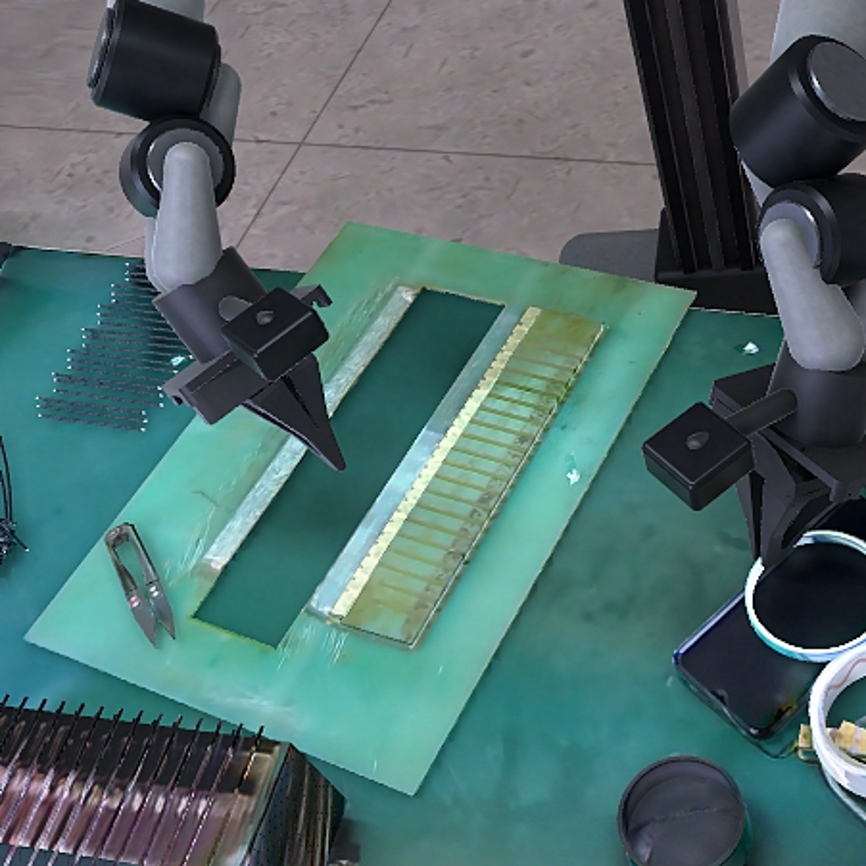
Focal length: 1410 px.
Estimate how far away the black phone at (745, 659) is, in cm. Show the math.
Actual size ≈ 7.6 cm
Endpoints: (704, 622), (801, 710)
Apparent size = sqrt((801 - 704)^2 + (710 - 622)^2) = 131 px
Depth = focal length * actual size / apparent size = 1410 * 7.6 / 131 = 81.8 cm
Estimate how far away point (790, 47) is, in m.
0.697
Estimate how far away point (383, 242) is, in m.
1.078
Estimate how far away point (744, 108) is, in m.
0.716
